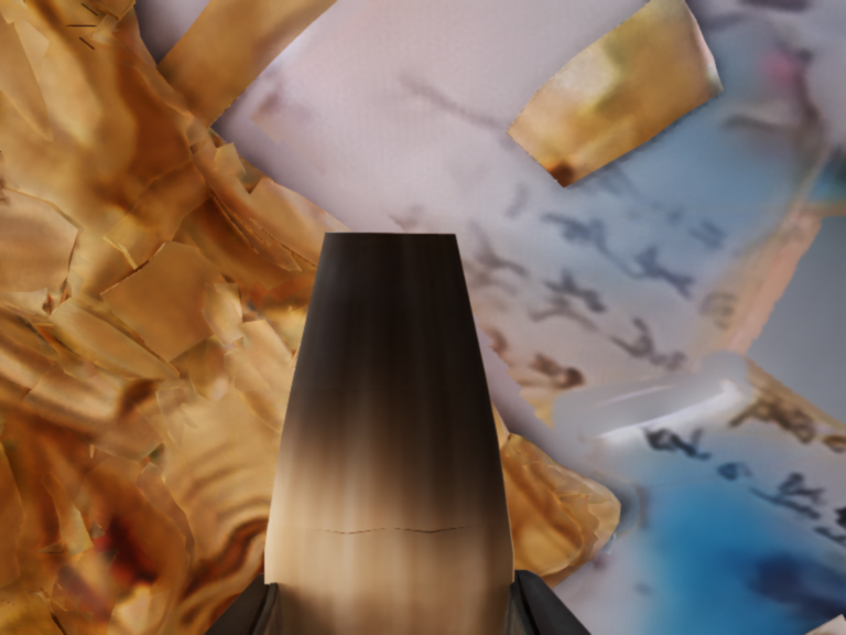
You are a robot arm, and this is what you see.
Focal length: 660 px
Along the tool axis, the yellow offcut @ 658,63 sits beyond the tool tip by 10.4 centimetres.
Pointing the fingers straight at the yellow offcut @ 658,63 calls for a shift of 6.7 centimetres right and 7.1 centimetres up.
